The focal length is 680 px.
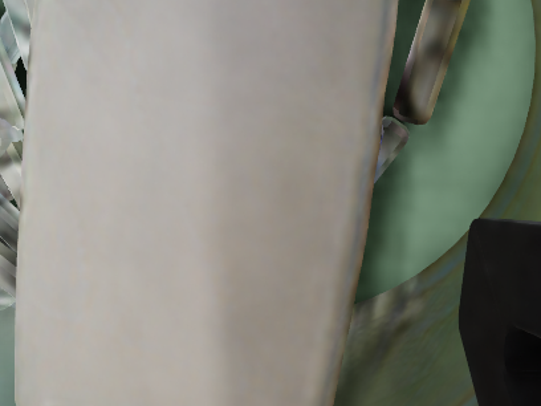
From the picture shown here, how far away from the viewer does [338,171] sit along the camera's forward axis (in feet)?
0.541

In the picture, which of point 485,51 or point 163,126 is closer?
point 163,126

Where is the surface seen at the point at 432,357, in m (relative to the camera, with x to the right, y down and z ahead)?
(0.048, 0.046, 0.203)

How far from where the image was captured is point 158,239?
0.182 m

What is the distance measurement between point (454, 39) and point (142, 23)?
0.258ft

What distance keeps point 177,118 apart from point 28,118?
0.166 feet

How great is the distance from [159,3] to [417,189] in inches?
4.09

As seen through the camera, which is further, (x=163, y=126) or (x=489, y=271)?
(x=163, y=126)

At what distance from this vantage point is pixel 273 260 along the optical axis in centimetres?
17.3

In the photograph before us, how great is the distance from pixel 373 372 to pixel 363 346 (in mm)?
13

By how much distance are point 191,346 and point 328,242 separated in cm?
4.8

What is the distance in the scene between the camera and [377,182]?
0.227 m

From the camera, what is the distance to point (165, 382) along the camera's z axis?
0.609ft

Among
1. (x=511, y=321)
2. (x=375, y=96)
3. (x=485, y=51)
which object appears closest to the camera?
(x=511, y=321)

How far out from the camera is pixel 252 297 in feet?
0.577

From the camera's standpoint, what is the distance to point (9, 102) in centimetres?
23.5

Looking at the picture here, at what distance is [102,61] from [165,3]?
0.025 metres

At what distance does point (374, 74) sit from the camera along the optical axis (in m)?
0.159

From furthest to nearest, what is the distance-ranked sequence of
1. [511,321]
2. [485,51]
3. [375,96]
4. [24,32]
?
[24,32] > [485,51] > [375,96] > [511,321]

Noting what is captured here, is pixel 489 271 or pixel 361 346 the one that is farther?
pixel 361 346

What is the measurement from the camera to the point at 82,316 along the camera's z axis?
19.3 centimetres

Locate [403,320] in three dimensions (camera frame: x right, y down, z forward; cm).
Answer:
(4.4, 3.9, 22.7)

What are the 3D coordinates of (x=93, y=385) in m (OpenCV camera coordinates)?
(-0.051, 0.052, 0.194)
